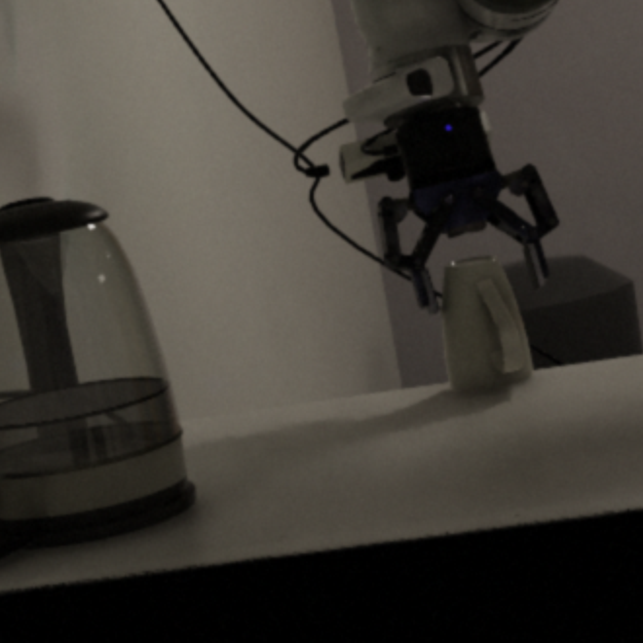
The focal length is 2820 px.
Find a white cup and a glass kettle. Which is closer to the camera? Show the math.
White cup: at (482, 334), depth ≈ 232.4 cm
Glass kettle: at (76, 384), depth ≈ 201.6 cm
Depths: 201.6 < 232.4
Answer: glass kettle
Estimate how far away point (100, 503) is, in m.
2.021
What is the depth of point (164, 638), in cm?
187.9
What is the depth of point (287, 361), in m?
4.153
